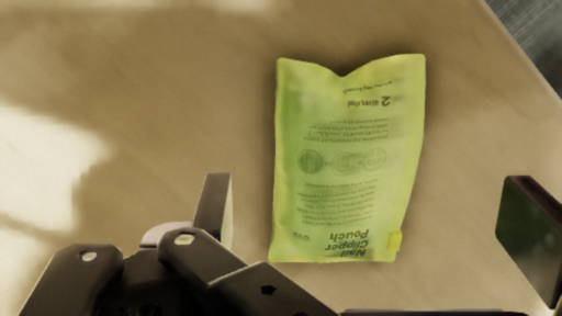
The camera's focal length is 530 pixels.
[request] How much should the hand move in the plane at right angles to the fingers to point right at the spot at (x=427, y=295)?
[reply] 1.9 inches to the right, 3.5 inches down
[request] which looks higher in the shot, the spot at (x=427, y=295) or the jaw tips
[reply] the jaw tips
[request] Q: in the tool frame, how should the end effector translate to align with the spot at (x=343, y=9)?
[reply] 0.0 inches to the left, 2.0 inches up
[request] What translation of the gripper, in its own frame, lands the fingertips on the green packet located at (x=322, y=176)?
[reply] 0.4 inches to the left, 0.5 inches down, 1.5 inches forward
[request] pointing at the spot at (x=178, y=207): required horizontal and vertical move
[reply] 2.9 inches to the left, 1.5 inches down
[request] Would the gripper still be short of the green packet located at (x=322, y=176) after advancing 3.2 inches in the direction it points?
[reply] no
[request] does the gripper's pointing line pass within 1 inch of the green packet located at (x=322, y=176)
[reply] yes
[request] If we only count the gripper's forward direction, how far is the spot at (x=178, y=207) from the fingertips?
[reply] 2.4 inches
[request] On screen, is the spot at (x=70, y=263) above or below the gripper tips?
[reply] below
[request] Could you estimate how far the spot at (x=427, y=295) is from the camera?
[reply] 10.4 inches
